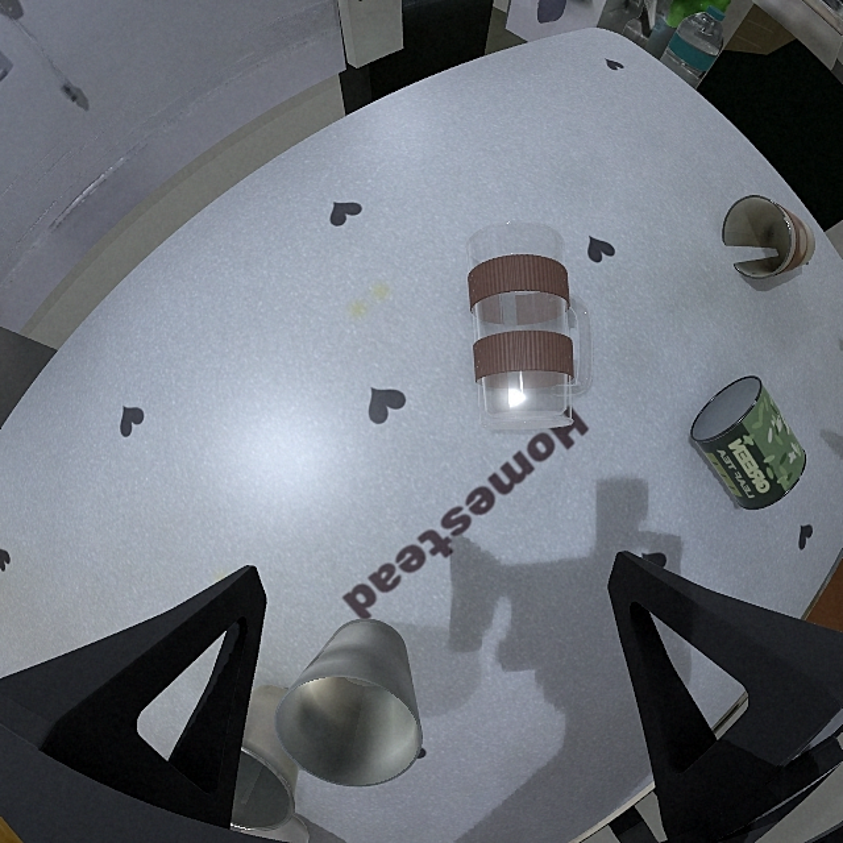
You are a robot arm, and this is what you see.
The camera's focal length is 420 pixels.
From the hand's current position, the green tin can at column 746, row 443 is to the right.
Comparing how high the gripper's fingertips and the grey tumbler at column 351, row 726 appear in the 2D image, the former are higher.
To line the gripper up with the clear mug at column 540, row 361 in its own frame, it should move 3 in to the right and 1 in up.
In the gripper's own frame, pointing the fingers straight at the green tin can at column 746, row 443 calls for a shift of 9 in to the right and 1 in down.
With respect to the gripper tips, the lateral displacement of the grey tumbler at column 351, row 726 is 2 in to the left.
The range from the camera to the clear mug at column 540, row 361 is 9 in.
